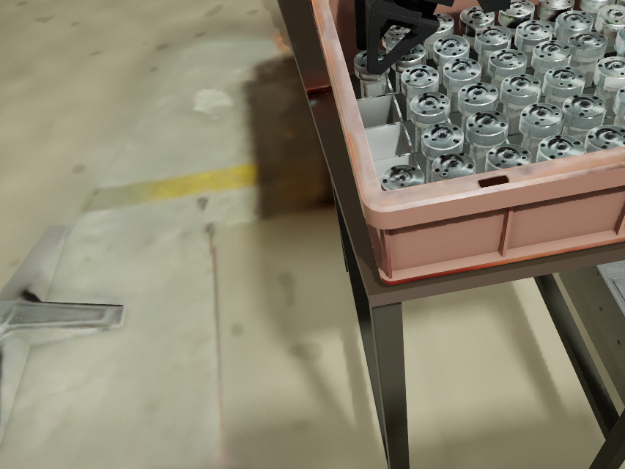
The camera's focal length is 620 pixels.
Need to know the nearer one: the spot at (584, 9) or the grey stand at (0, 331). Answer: the spot at (584, 9)
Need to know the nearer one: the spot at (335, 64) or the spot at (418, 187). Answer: the spot at (418, 187)
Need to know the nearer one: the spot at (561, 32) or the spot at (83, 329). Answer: the spot at (561, 32)
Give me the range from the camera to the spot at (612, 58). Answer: 567 millimetres
